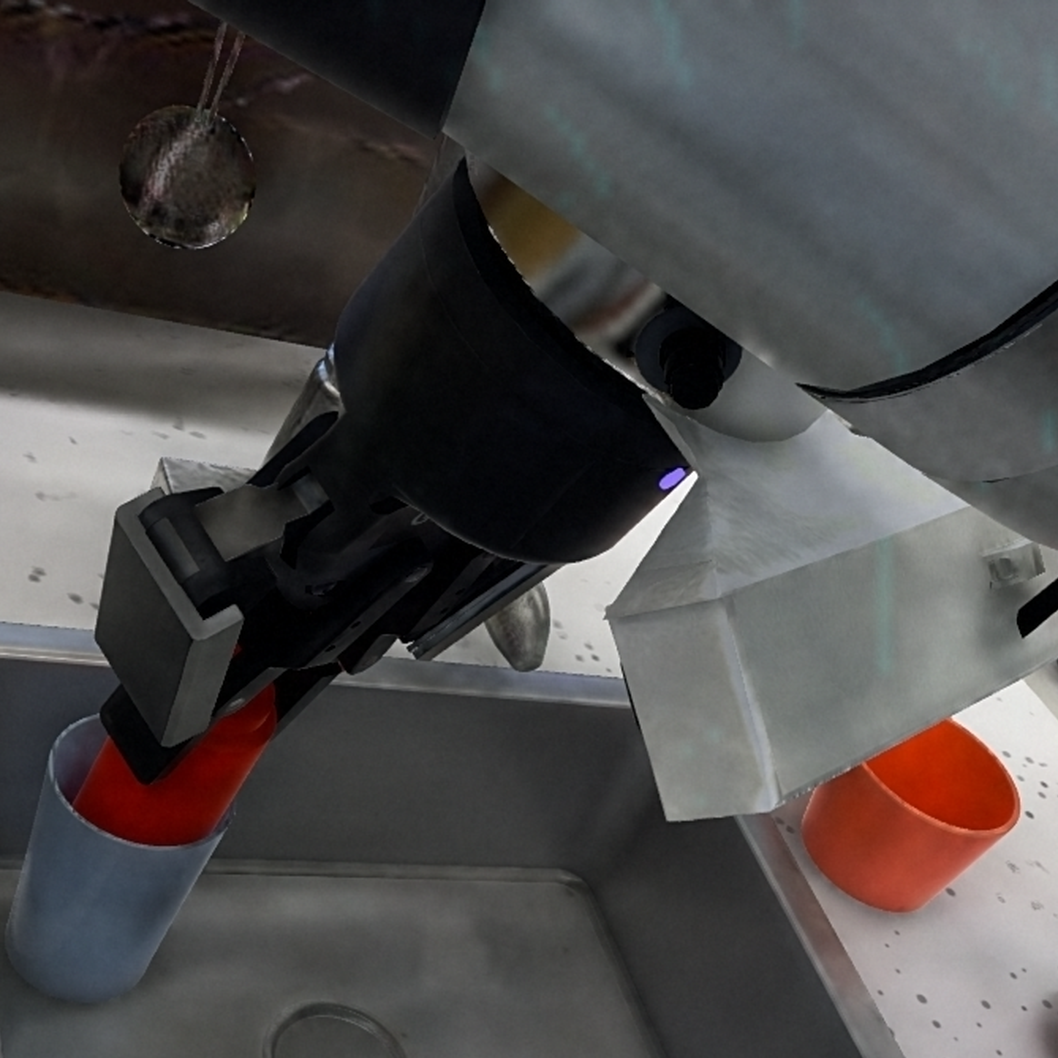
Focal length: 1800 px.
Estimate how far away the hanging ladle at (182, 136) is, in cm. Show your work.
Real size ≈ 3.4 cm
Edges: (125, 141), (238, 132)
Apparent size = √((238 − 125)² + (141 − 132)²) = 113 px
Depth = focal length × real size / apparent size = 1800 × 3.4 / 113 = 54.2 cm
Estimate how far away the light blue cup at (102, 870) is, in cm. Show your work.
Real size ≈ 4.3 cm
Edges: (31, 830), (176, 913)
Apparent size = √((176 − 31)² + (913 − 830)²) = 167 px
Depth = focal length × real size / apparent size = 1800 × 4.3 / 167 = 46.3 cm
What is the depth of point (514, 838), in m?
0.571
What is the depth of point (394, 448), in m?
0.335
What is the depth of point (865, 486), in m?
0.328
